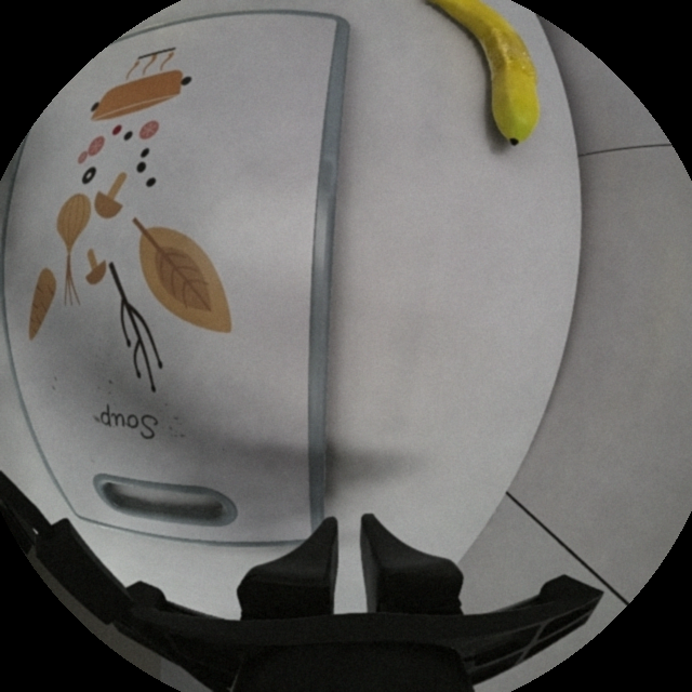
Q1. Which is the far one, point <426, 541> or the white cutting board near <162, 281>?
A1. Point <426, 541>

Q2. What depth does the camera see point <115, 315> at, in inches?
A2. 3.6 inches

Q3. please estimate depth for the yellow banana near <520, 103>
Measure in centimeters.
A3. 8.9 centimeters

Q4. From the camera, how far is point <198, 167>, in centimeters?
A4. 8.5 centimeters

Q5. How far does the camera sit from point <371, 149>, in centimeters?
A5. 11.2 centimeters

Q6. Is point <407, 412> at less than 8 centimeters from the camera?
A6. No

